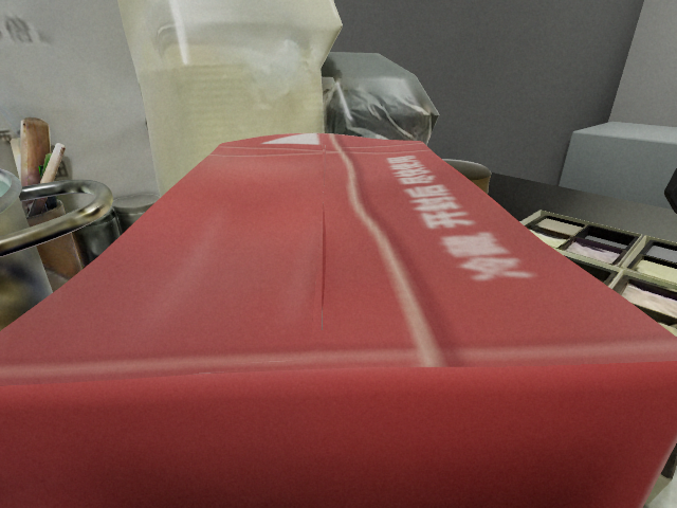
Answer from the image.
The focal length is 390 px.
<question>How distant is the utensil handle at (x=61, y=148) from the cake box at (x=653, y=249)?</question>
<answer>From the cake box at (x=653, y=249) to the utensil handle at (x=61, y=148) it is 89.3 cm.</answer>
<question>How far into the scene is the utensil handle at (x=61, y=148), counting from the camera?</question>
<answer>The picture puts the utensil handle at (x=61, y=148) at a depth of 46.5 cm.</answer>
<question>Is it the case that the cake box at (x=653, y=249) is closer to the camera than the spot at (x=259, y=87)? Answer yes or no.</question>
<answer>no</answer>
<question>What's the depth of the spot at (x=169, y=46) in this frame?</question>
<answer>The depth of the spot at (x=169, y=46) is 38.6 cm.</answer>
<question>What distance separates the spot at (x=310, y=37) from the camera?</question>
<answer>In this image, the depth of the spot at (x=310, y=37) is roughly 43.7 cm.</answer>
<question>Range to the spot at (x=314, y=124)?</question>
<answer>The camera sees the spot at (x=314, y=124) at a depth of 48.7 cm.</answer>
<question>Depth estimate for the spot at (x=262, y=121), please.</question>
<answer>The picture puts the spot at (x=262, y=121) at a depth of 44.6 cm.</answer>
